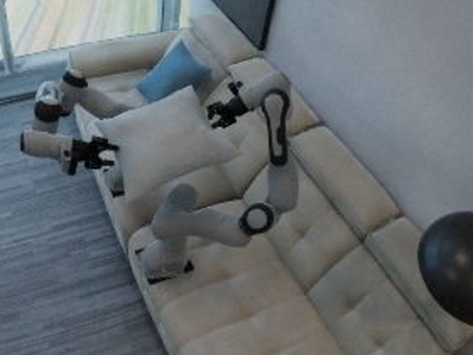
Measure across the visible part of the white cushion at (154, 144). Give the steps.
Actual span ≈ 36.6 cm
Edge pixels: (116, 160), (210, 123)
Span in the image = √((210 - 116)² + (160 - 123)²) = 101 px
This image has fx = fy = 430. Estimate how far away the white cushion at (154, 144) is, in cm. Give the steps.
Depth = focal length × actual span / span in the image = 430 × 36.6 / 101 = 155.8 cm
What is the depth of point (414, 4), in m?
1.464
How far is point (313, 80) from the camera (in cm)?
212.0
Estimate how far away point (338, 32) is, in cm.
187.3
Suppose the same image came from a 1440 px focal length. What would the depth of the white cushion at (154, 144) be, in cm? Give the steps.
Depth = focal length × actual span / span in the image = 1440 × 36.6 / 101 = 521.8 cm
